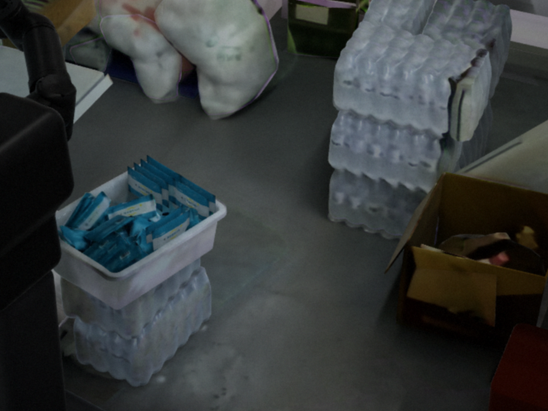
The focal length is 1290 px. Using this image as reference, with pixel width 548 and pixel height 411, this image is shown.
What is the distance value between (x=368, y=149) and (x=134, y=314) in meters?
1.015

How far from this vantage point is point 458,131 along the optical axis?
393.8 centimetres

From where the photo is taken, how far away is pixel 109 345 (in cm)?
360.3

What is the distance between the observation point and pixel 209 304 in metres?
3.839

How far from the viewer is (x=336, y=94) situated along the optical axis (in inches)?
159.11

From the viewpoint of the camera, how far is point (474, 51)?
3995mm

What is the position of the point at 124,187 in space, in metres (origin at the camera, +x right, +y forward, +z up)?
(-0.411, 3.556, 0.050)

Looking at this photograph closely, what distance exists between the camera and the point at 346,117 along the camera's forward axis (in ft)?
13.303

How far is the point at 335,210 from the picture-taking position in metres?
4.252

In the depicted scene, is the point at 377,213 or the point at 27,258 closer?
the point at 27,258

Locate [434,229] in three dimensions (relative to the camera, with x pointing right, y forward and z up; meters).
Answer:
(0.511, 4.102, -0.075)

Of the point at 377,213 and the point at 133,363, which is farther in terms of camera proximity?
the point at 377,213

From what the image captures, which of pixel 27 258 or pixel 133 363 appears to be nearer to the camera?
pixel 27 258

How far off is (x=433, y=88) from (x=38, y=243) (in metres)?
1.595

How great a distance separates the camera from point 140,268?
3.268 meters

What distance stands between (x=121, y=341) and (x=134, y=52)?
146.2 cm

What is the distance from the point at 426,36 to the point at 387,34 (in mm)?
121
